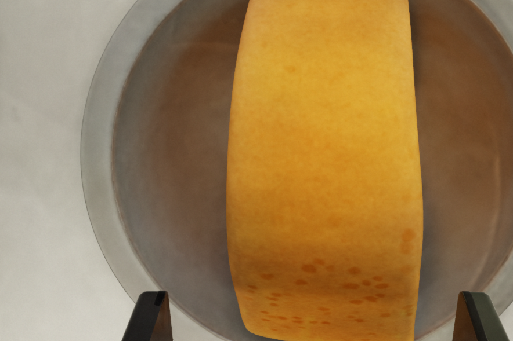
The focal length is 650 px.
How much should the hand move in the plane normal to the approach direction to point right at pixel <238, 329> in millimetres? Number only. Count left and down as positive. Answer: (25, 53)
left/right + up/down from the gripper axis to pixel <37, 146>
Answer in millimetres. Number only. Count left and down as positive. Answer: (92, -14)
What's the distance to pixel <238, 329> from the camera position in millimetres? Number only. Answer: 237
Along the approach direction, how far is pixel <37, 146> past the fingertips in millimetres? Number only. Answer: 64
